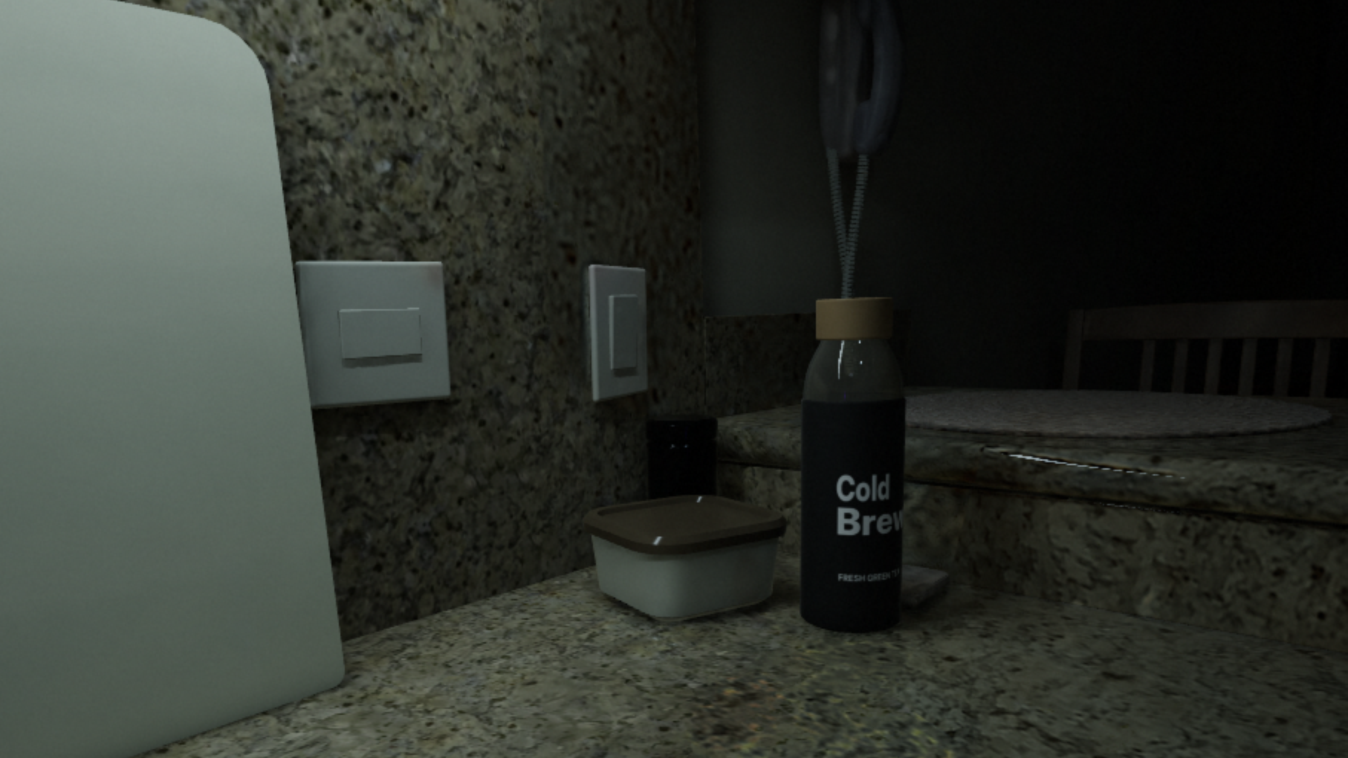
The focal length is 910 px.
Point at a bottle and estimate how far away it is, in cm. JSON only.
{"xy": [846, 592], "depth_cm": 63.1}
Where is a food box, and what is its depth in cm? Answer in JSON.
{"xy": [684, 538], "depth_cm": 64.9}
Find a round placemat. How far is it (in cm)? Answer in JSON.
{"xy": [1012, 412], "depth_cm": 87.1}
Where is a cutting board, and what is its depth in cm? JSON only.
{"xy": [36, 268], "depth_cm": 47.2}
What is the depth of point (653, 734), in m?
0.495
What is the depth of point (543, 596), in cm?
74.9
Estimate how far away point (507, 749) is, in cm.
48.4
